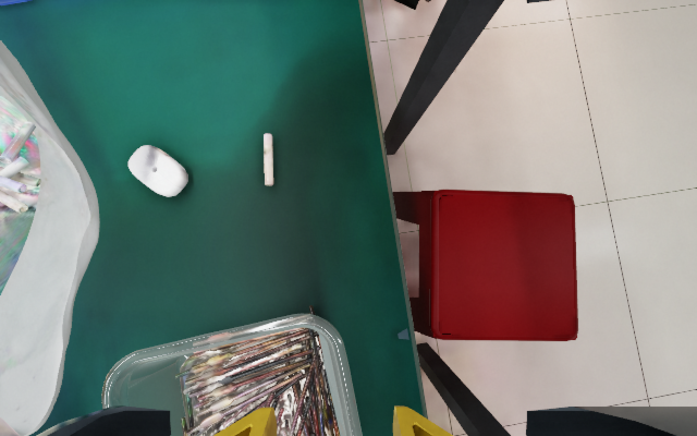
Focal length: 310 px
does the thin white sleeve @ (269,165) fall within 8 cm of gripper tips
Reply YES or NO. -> NO.
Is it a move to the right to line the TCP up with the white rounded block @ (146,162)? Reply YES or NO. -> NO.
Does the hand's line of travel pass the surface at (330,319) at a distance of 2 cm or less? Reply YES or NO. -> NO.
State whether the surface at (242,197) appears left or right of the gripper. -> Left.
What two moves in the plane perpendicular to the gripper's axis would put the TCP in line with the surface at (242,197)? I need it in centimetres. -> Left by 6 cm / up by 2 cm.
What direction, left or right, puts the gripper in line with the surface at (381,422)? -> Right.
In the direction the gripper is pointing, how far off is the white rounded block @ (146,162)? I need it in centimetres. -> 12 cm.
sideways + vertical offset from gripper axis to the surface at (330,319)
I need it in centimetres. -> Left by 1 cm / down by 5 cm.
